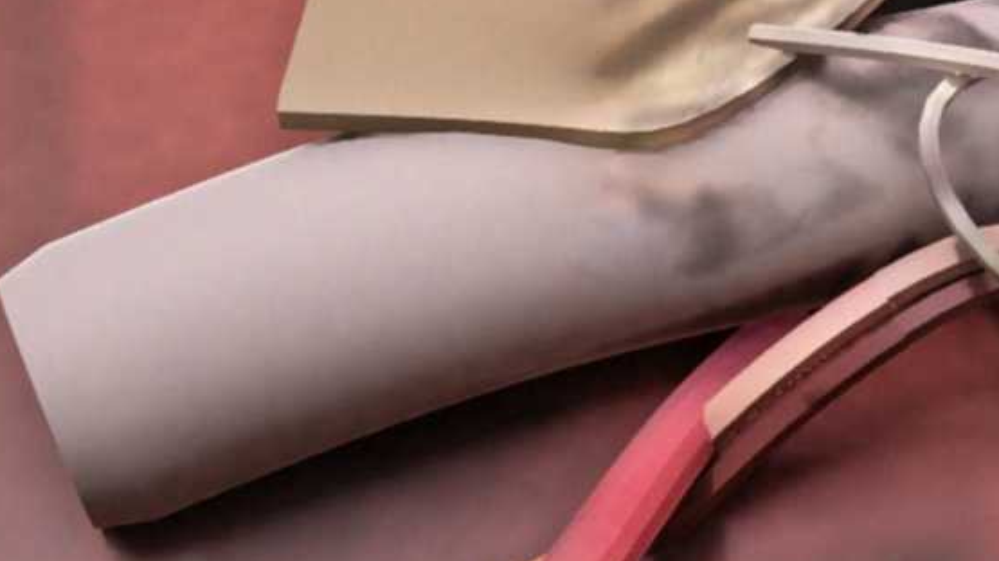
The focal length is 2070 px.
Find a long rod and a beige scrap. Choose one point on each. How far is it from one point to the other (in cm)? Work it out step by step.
Long rod: at (269, 347), depth ≈ 11.9 cm
Beige scrap: at (432, 8), depth ≈ 13.3 cm
Gap across the image ≈ 2.1 cm
Depth gap = 13.3 - 11.9 = 1.4 cm
Distance = √(gap across the image² + depth gap²) = √(2.1² + 1.4²) = 2.5 cm
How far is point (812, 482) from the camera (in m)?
0.130
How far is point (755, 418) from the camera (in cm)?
12.6
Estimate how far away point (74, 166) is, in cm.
15.1
